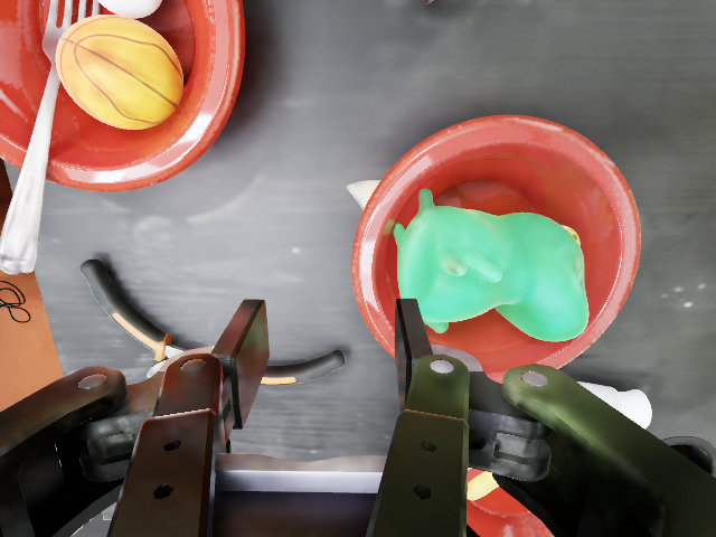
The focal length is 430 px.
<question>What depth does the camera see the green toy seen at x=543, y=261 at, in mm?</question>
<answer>250 mm</answer>
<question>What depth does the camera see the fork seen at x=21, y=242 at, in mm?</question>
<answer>231 mm</answer>
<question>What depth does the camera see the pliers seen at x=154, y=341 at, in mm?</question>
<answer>323 mm</answer>
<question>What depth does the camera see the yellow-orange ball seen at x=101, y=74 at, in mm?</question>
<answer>220 mm</answer>
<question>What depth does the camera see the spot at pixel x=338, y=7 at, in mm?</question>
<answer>260 mm</answer>
